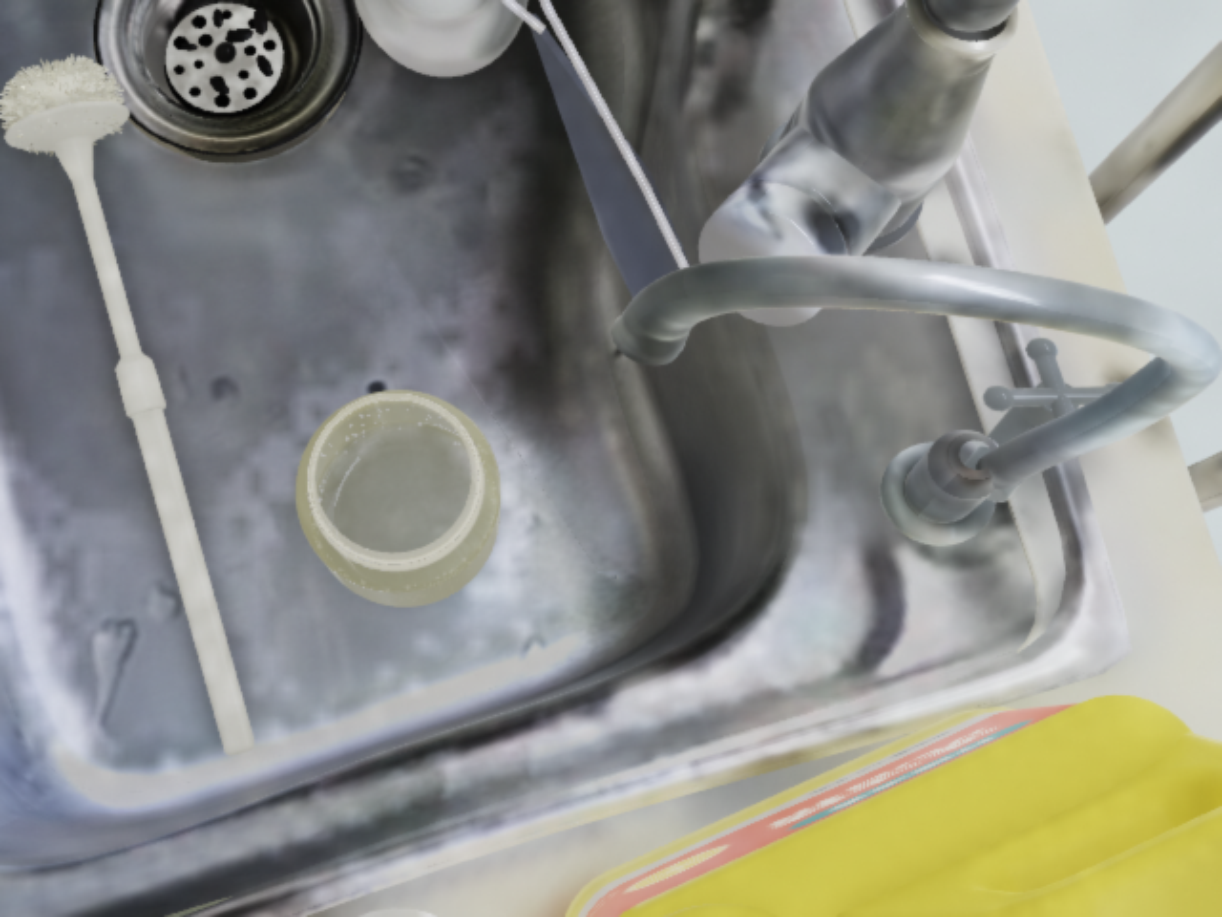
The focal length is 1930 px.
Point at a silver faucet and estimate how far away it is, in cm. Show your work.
Location: (854, 138)
Opposite edges: (828, 65), (960, 150)
Apparent span = √((960 − 828)² + (150 − 65)²) = 157 px
Physical span ≈ 4.4 cm
Depth = focal length × physical span ÷ apparent span = 1930 × 4.4 ÷ 157 = 54.1 cm
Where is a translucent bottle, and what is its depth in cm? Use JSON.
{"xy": [413, 488], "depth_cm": 78.4}
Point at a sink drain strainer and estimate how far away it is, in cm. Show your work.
Location: (308, 29)
Opposite edges: (128, 64), (326, 64)
Apparent span = 326 − 128 = 198 px
Physical span ≈ 8.2 cm
Depth = focal length × physical span ÷ apparent span = 1930 × 8.2 ÷ 198 = 79.9 cm
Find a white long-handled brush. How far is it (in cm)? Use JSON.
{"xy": [63, 128], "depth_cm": 76.3}
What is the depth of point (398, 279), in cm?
80.0
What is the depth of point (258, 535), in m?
0.778
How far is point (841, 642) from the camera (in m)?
0.589
